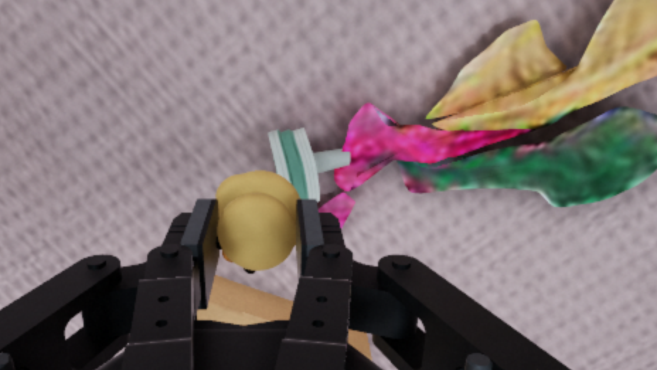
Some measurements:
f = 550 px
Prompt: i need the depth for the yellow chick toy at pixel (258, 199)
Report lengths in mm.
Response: ~180 mm

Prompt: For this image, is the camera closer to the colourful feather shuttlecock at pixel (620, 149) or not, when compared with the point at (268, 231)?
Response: no

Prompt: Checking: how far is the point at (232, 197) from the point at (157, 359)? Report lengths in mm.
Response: ~98 mm

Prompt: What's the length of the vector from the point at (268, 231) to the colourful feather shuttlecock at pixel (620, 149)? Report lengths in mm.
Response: ~184 mm

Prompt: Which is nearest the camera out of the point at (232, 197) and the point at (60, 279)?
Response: the point at (60, 279)

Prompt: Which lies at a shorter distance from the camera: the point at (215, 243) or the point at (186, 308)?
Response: the point at (186, 308)

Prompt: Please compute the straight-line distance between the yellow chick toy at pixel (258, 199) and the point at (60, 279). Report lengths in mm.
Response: ~68 mm

